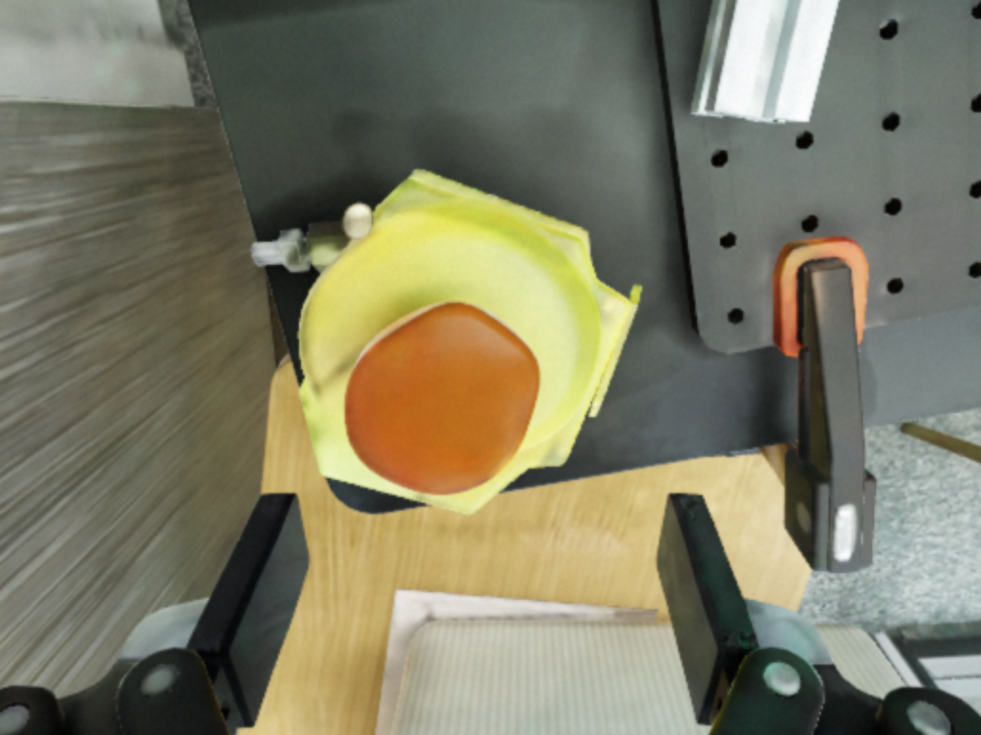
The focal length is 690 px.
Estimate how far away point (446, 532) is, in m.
0.386
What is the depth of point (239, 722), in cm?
11.5
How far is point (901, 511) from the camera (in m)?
1.146
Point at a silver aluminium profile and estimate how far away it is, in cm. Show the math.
Pixel: (785, 12)
Endpoints: (708, 19), (828, 43)
Apparent size = √((828 - 708)² + (43 - 19)²) = 122 px
Physical size ≈ 3.3 cm
Distance = focal length × physical size / apparent size = 690 × 3.3 / 122 = 18.7 cm
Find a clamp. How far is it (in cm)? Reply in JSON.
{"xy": [820, 488], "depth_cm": 21.3}
